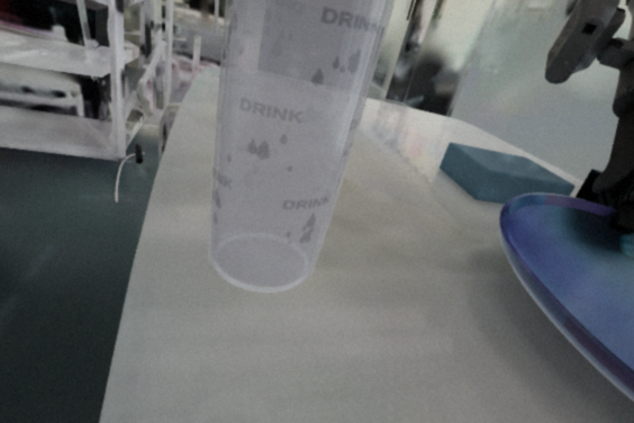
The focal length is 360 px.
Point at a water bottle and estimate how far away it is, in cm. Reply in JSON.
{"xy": [306, 107], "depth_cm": 14.7}
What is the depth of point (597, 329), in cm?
22.1
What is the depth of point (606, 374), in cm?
17.8
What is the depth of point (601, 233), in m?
0.334
